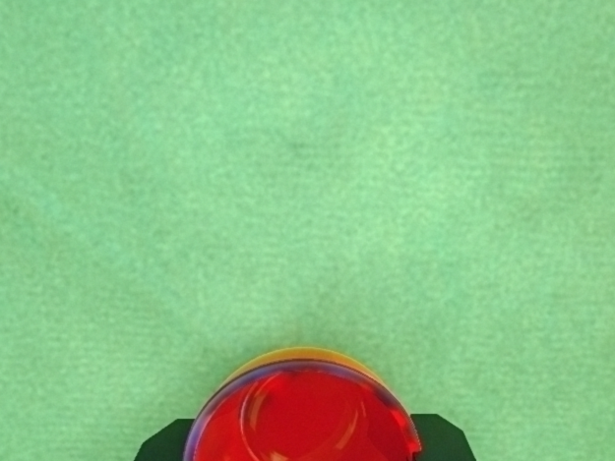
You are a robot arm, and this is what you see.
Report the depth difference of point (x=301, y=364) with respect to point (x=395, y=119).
-2.9 centimeters

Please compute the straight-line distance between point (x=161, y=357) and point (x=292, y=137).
6.3 centimeters

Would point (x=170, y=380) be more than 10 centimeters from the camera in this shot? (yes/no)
yes

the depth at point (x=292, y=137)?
14.0 centimeters

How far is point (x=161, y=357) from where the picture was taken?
14.7 centimeters

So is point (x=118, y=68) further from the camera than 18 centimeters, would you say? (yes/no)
no

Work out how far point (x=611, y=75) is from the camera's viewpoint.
13.8 centimeters

